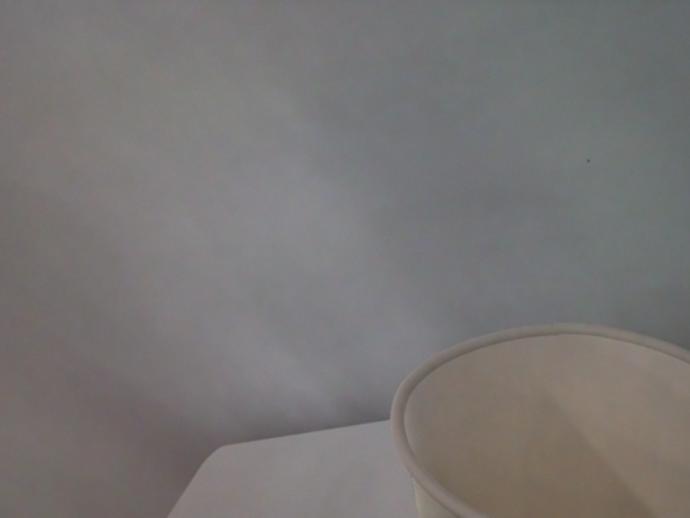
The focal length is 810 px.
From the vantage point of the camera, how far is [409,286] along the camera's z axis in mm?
597

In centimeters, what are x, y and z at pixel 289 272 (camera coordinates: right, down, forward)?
(-4.4, 1.1, 65.2)

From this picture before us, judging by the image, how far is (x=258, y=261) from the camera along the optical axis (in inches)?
26.07

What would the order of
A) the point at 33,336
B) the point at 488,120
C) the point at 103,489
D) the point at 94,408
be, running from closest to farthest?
1. the point at 488,120
2. the point at 33,336
3. the point at 94,408
4. the point at 103,489

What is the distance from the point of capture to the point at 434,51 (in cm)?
44.7

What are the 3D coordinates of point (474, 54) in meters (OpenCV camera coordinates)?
(0.069, -0.110, 0.438)

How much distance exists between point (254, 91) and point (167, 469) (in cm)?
71.1

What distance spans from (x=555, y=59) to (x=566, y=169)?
2.76 inches

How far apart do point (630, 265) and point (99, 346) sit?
24.89 inches

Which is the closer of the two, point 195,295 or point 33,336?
point 195,295

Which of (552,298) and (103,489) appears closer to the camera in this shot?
(552,298)

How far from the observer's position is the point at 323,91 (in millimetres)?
503

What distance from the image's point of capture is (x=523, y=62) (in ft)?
1.40

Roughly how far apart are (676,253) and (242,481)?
1.650 feet

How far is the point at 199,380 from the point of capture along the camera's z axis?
2.831 feet

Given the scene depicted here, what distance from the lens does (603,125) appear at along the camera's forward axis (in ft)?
1.42

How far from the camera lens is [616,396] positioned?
0.600 feet

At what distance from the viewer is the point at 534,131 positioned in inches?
17.89

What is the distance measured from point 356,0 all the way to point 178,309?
1.366 ft

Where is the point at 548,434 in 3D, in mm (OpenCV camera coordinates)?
(47, 41, 191)

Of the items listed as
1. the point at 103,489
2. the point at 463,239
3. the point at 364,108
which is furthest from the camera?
the point at 103,489

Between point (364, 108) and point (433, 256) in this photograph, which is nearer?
point (364, 108)
